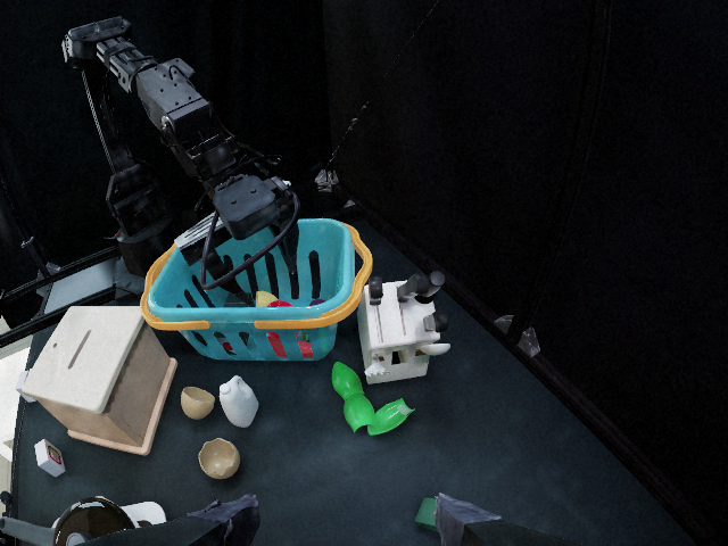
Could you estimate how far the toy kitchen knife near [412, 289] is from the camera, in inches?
11.5 inches

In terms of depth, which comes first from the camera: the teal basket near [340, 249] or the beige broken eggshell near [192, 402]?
The beige broken eggshell

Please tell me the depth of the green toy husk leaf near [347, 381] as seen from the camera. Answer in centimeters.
39.2 centimeters

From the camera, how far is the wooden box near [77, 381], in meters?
0.261 meters

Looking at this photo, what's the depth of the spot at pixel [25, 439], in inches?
11.0 inches

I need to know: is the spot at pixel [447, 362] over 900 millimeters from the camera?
No

